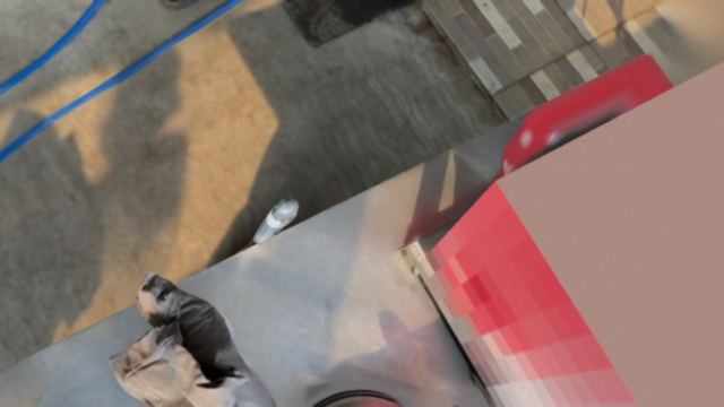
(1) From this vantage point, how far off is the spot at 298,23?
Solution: Close to 2.014 m.
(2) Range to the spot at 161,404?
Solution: Depth: 0.832 m.
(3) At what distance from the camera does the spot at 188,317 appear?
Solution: Maybe 0.840 m.
